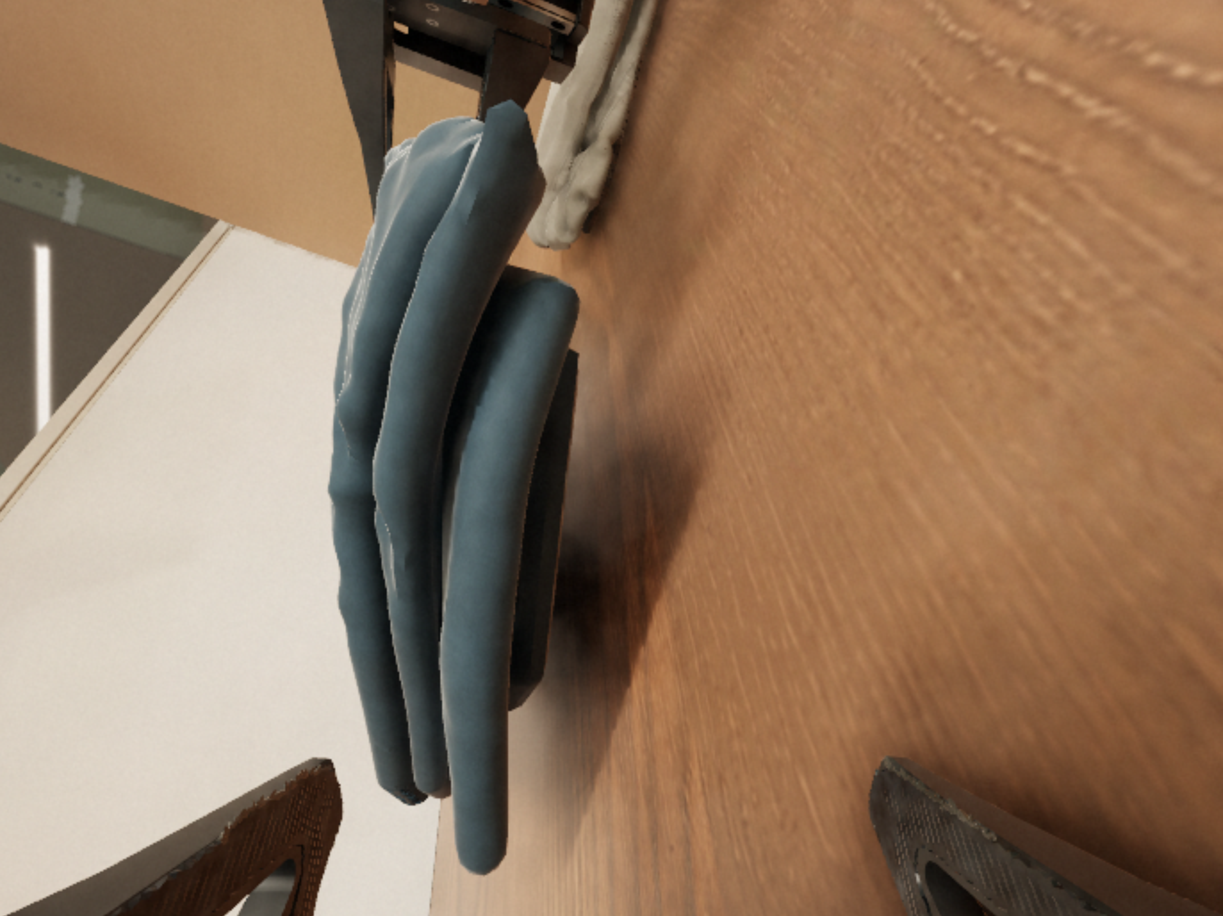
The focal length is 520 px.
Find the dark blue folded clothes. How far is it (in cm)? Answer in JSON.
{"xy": [460, 638], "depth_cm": 13.7}
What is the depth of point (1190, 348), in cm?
7.5
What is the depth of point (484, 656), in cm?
13.8
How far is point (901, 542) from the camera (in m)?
0.109
